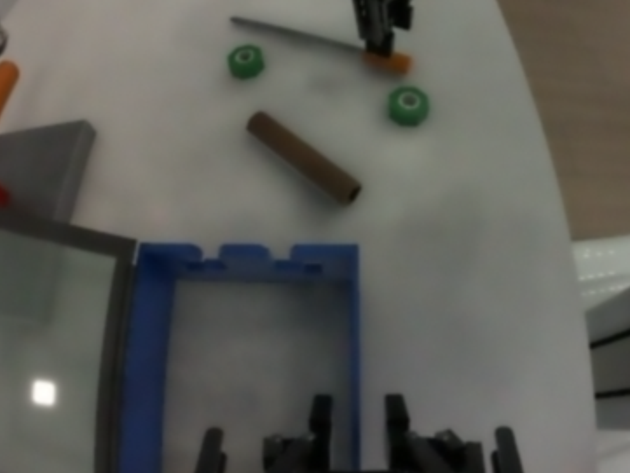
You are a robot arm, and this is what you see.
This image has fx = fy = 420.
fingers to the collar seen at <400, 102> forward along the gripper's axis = 13.3 cm
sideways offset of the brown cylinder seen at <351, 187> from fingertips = Left 0.3 cm
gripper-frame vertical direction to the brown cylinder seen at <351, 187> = Up
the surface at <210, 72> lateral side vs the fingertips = Left
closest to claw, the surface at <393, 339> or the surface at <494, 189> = The surface at <393, 339>
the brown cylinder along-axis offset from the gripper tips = 9.5 cm
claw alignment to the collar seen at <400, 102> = Right 2.9 cm and up 14.0 cm
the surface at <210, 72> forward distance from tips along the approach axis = 16.8 cm
